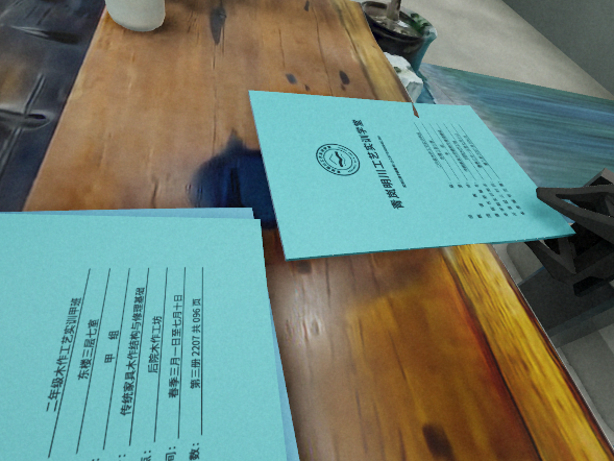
### From this vantage point, how far off is the spot at pixel <395, 286> in inches?
10.6 inches, roughly.

### What distance separates the teal booklet near <383, 159> from the camera in inches?
Maybe 14.0 inches.

### From the camera, how far is the spot at pixel <544, 312> in inches?
It's roughly 27.9 inches from the lens.

